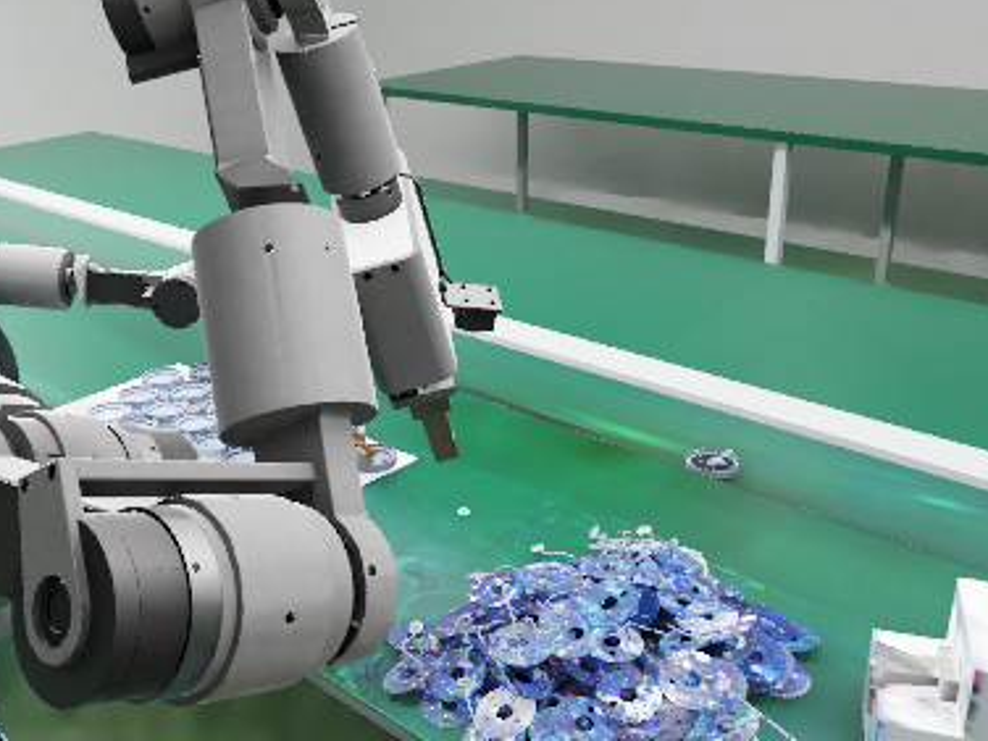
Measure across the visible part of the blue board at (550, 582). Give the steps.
Actual size: about 5.5 cm
Opposite edges: (517, 574), (575, 588)
Apparent size = sqrt((575 - 517)^2 + (588 - 574)^2) = 60 px
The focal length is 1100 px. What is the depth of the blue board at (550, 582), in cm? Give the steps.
Distance from the camera = focal length * actual size / apparent size = 1100 * 5.5 / 60 = 100.8 cm
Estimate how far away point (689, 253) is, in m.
2.231
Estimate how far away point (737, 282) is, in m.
2.052
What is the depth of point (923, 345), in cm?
173.5
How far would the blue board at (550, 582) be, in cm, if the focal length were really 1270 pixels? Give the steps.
Distance from the camera = focal length * actual size / apparent size = 1270 * 5.5 / 60 = 116.4 cm
